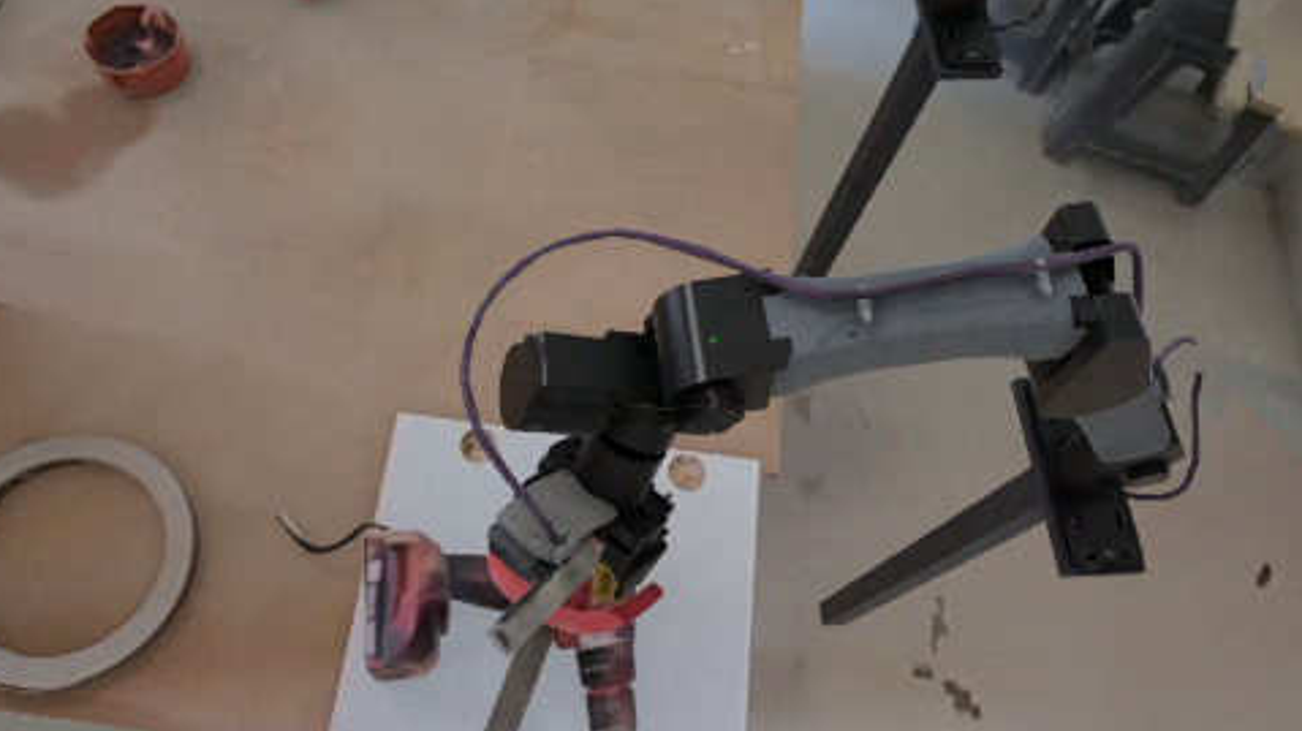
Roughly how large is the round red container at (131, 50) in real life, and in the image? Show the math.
Physical size ≈ 11.8 cm
Opposite edges: (113, 2), (160, 95)
Apparent size = √((160 − 113)² + (95 − 2)²) = 104 px
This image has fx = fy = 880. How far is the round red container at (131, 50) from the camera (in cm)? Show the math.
Depth = focal length × physical size / apparent size = 880 × 11.8 / 104 = 99.8 cm
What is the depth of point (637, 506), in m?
0.641
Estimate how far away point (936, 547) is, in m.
1.153
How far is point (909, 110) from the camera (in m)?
1.248
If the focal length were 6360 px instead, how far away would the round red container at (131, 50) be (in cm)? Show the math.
Depth = focal length × physical size / apparent size = 6360 × 11.8 / 104 = 721.6 cm
